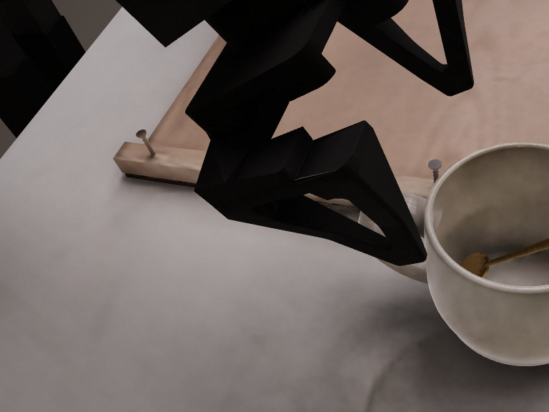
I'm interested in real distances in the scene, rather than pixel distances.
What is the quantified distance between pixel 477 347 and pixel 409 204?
0.249ft

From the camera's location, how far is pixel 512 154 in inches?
11.84

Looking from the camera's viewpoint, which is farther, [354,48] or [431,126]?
[354,48]

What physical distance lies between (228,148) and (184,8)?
5.0 centimetres

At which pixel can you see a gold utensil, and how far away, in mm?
[477,259], 333 mm

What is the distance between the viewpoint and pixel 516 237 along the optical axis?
0.345 m

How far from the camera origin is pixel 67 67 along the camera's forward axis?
0.983m

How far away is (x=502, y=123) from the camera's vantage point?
1.345 feet

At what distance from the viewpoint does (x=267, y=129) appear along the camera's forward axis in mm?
232

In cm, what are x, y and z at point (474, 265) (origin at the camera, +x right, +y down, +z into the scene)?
(10.8, 3.2, 33.7)

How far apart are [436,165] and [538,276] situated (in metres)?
0.081

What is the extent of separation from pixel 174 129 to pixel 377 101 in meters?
0.159

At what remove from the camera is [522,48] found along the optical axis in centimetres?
45.0

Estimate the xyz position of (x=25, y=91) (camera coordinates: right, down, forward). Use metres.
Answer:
(-0.354, -0.162, 0.915)

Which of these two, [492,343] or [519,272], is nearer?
[492,343]

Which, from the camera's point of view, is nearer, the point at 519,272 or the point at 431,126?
the point at 519,272

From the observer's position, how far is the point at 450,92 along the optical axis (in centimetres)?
30.5

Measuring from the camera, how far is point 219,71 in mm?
233
